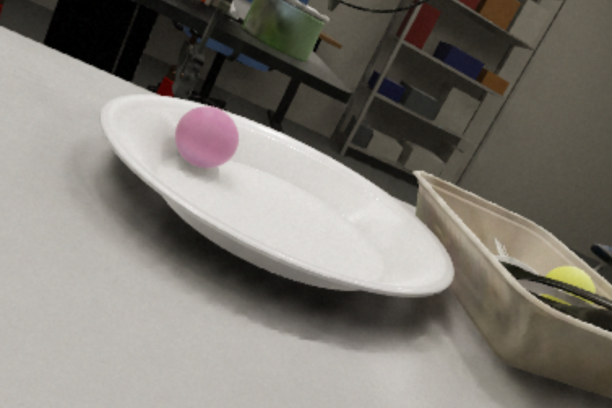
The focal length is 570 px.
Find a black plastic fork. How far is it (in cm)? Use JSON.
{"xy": [590, 314], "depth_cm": 36.0}
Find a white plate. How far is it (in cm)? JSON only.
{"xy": [275, 182], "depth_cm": 41.9}
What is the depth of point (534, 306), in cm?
30.3
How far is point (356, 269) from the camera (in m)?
0.347
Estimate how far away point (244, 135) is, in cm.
42.8
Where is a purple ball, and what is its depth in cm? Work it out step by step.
Pixel: (211, 142)
Edge pixels: (206, 105), (206, 169)
Span in pixels = 169 − 105 = 64 px
True span ≈ 4.0 cm
Distance = focal length × true span / span in pixels = 570 × 4.0 / 64 = 35.6 cm
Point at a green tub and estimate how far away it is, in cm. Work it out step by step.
Pixel: (273, 26)
Edge pixels: (250, 9), (316, 42)
Span in pixels = √((316 − 250)² + (42 − 9)²) = 74 px
True span ≈ 9.6 cm
Distance = focal length × true span / span in pixels = 570 × 9.6 / 74 = 73.9 cm
